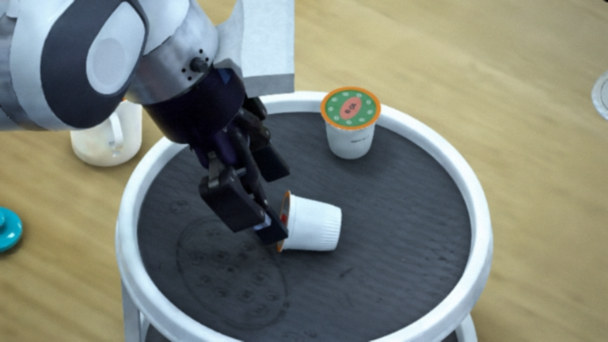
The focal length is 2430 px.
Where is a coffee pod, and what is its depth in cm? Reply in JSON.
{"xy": [296, 211], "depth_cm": 194.3}
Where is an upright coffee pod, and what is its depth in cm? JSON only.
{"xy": [361, 112], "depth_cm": 201.9}
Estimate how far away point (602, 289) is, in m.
2.181
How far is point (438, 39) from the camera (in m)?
2.411
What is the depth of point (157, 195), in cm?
200.8
